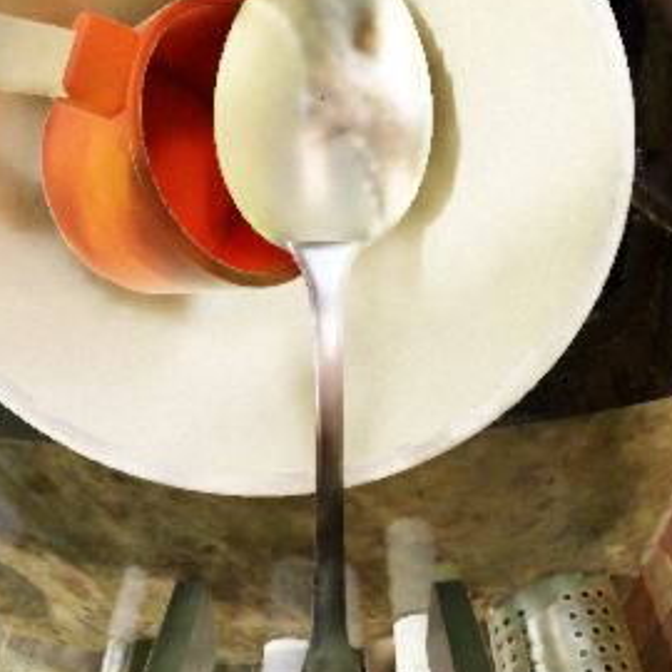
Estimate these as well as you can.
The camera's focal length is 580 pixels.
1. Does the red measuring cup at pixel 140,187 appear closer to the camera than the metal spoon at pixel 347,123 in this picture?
yes
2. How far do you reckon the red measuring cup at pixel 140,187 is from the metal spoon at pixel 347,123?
4.4 centimeters
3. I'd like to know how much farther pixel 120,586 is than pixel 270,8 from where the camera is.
28.5 centimeters
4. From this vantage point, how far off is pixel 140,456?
10.2 centimeters
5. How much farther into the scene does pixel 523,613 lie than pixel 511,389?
27.1 centimeters
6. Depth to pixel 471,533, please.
32.9 centimeters
